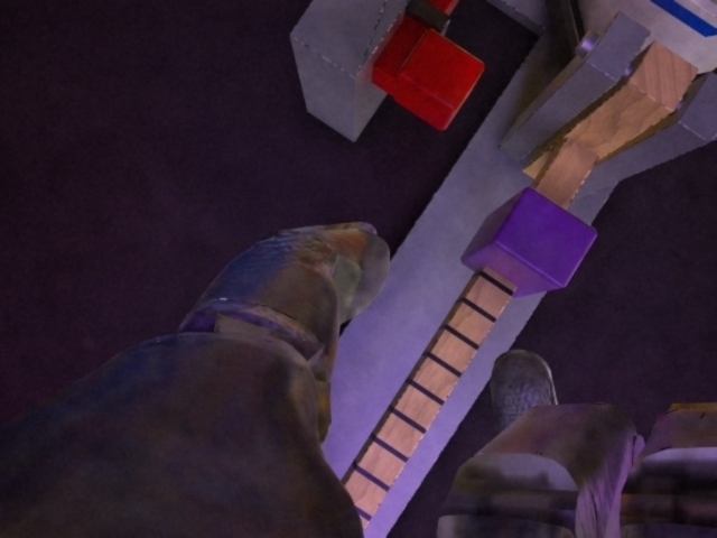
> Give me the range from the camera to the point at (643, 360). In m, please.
Looks like 0.280 meters.
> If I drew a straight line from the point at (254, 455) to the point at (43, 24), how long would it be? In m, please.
I get 0.281 meters.
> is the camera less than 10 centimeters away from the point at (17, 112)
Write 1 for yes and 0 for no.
0
